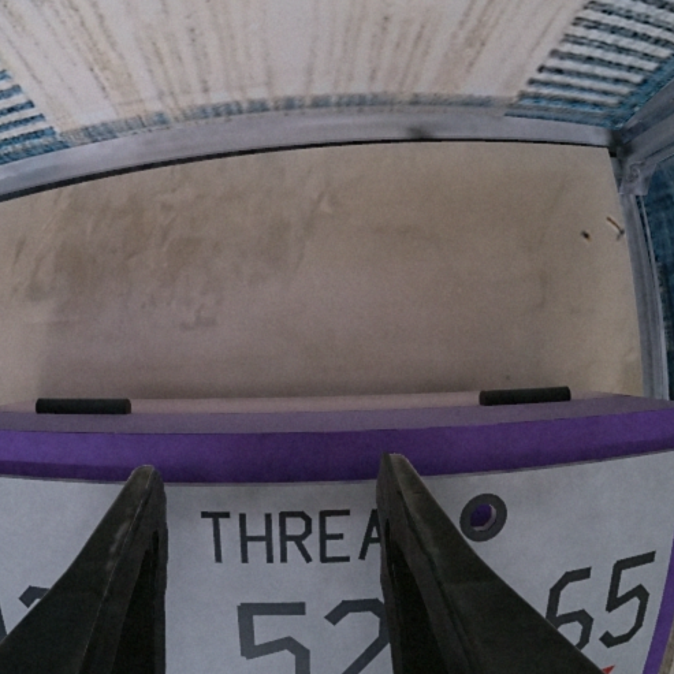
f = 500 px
- How much distance separates the camera from the point at <548, 166>?
- It's about 24.2 cm away.
- How far is the point at <320, 587> to the point at <204, 410>?
- 7.8 cm or so.
- So how far away from us is the point at <606, 226> in this picture?
- 24.4 cm or so.
